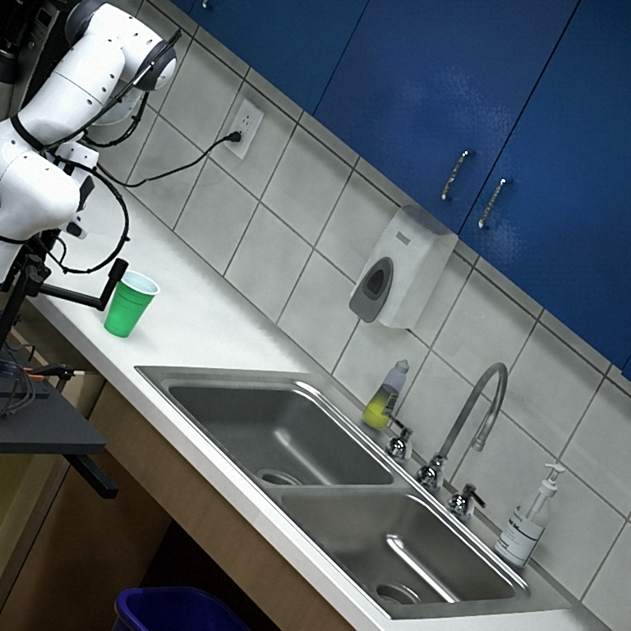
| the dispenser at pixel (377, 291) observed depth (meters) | 5.0 |
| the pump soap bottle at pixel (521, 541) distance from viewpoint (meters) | 4.7 |
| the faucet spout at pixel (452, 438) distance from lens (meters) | 4.9 |
